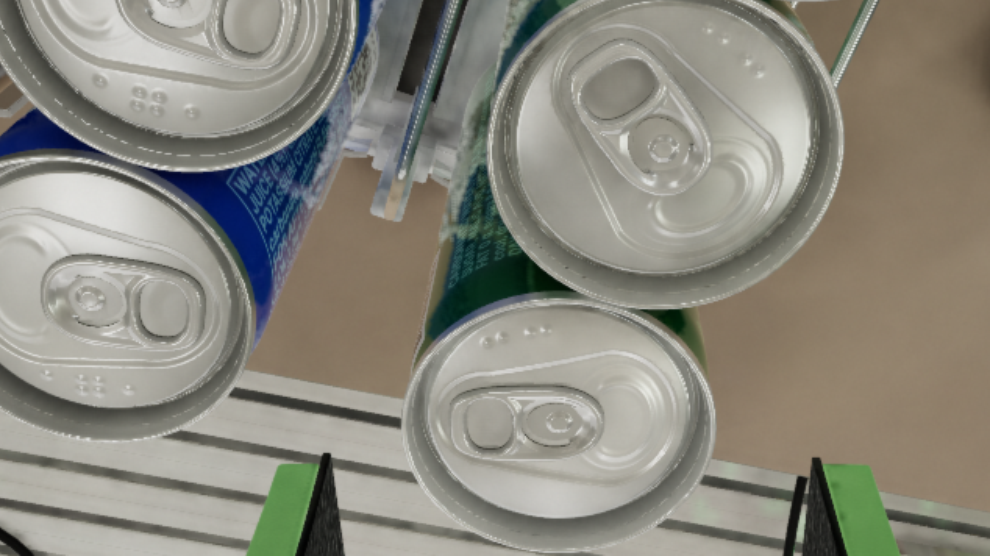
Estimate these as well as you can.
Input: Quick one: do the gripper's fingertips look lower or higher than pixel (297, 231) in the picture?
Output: lower
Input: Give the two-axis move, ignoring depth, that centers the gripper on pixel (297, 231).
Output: 48mm to the left, 15mm up
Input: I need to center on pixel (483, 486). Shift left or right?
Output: left
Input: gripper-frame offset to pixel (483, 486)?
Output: 15mm to the left, 22mm down, 27mm forward
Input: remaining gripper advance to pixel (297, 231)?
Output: 50mm
